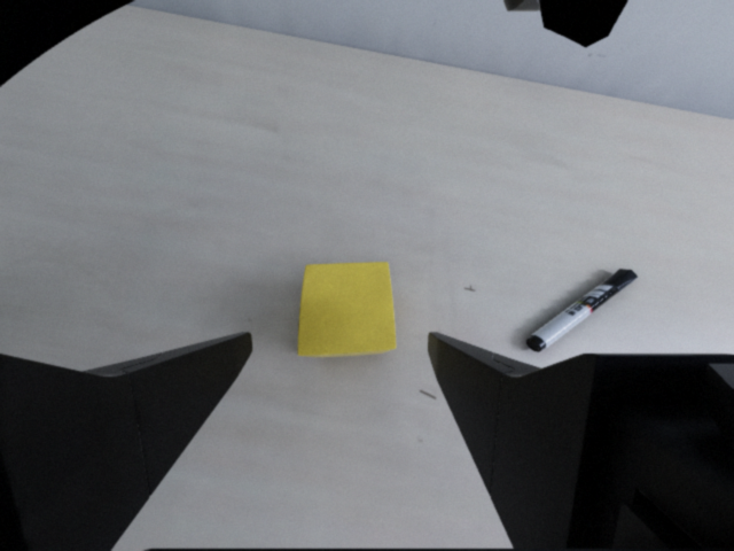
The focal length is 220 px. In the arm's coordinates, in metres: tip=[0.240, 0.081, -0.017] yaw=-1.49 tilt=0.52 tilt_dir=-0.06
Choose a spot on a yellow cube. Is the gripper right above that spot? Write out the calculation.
Yellow cube: pixel (345, 311)
Going straight down, the gripper lands at: (341, 346)
Gap right in the image ≈ 0.002 m
Gap up in the image ≈ 0.022 m
Image right, in the arm's axes = (cos(yaw), sin(yaw)) = (cos(-1.49), sin(-1.49)) = (0.081, -0.997)
Image up, in the arm's axes = (-sin(yaw), cos(yaw)) = (0.997, 0.081)
Move = gap right × image right + gap up × image up = 0.002 × (0.081, -0.997) + 0.022 × (0.997, 0.081) = (0.022, 0.000) m
Goal = tip + move = (0.240, 0.081) + (0.022, 0.000) = (0.262, 0.081) m
Distance to move = √(0.022² + 0.000²) = 0.022 m
Lined up (within 0.02 m)? 0.022 ≥ 0.02, so no
